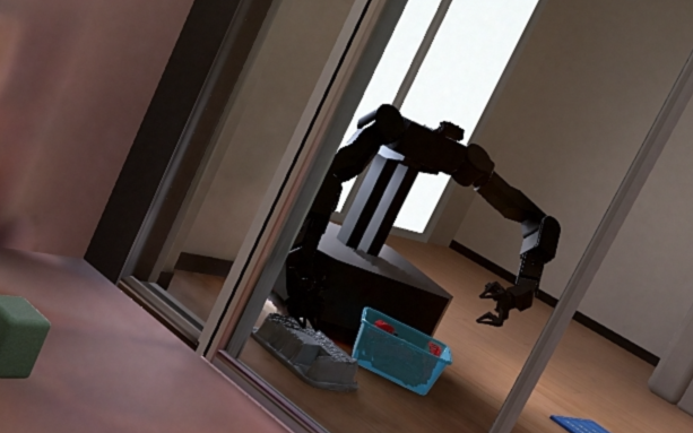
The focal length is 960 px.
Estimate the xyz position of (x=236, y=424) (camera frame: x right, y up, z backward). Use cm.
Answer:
(-24.6, -46.7, -213.7)

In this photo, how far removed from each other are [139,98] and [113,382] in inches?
36.01

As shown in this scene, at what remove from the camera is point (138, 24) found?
253.3cm

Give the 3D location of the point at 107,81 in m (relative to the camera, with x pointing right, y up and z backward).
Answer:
(-0.637, 0.359, -2.542)

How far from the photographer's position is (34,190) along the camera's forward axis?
2519mm

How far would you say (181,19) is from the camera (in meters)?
2.632

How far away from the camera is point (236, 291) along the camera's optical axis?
240.0cm

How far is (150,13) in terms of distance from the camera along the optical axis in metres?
2.547

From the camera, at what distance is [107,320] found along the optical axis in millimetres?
2375

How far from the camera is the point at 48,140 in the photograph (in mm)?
2482

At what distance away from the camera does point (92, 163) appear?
2.621 m

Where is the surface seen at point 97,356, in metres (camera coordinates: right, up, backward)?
(-0.561, -0.316, -2.135)

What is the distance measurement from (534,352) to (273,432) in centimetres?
64.0

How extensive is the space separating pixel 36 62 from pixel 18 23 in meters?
0.117

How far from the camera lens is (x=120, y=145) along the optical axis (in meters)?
2.667
